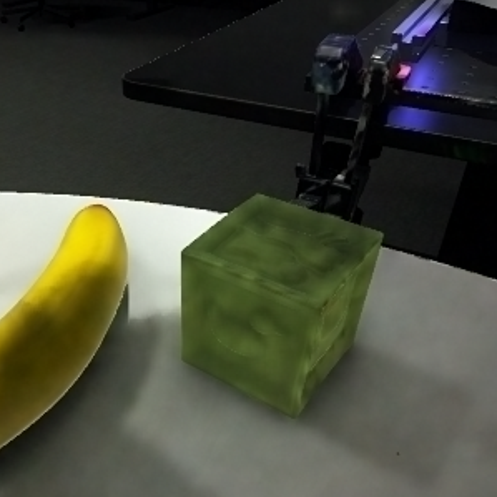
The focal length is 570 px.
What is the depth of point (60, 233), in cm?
31.5
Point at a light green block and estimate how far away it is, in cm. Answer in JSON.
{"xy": [278, 348], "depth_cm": 19.9}
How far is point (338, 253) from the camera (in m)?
0.199
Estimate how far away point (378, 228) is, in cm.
180.5
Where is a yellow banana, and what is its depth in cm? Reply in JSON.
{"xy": [85, 270], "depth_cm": 22.6}
